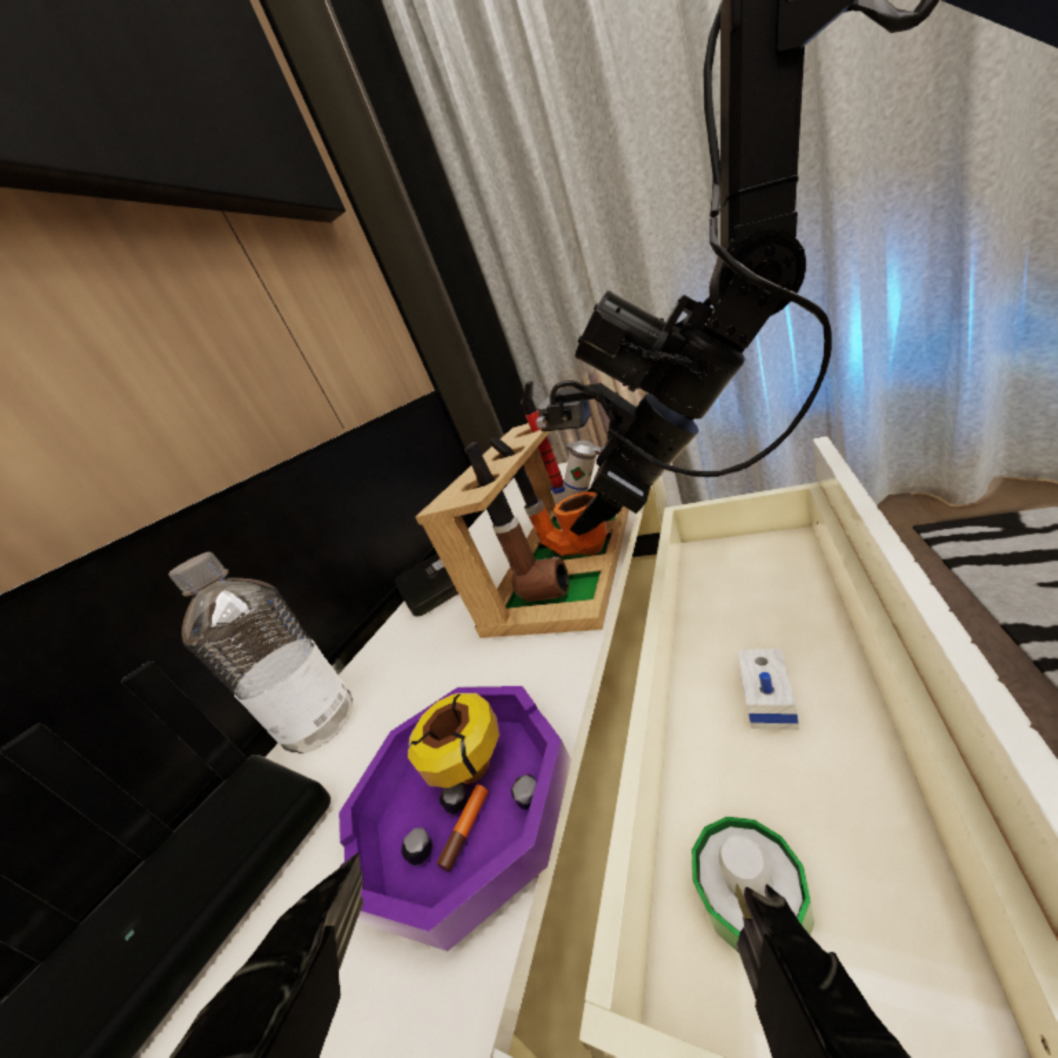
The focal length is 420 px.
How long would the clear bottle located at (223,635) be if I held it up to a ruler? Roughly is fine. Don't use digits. Sixteen centimetres.
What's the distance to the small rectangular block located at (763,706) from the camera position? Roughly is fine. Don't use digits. Thirty-four centimetres.
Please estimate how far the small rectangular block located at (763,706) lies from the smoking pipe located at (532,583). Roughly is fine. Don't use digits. Twenty-two centimetres.
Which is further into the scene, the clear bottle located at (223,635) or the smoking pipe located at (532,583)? The smoking pipe.
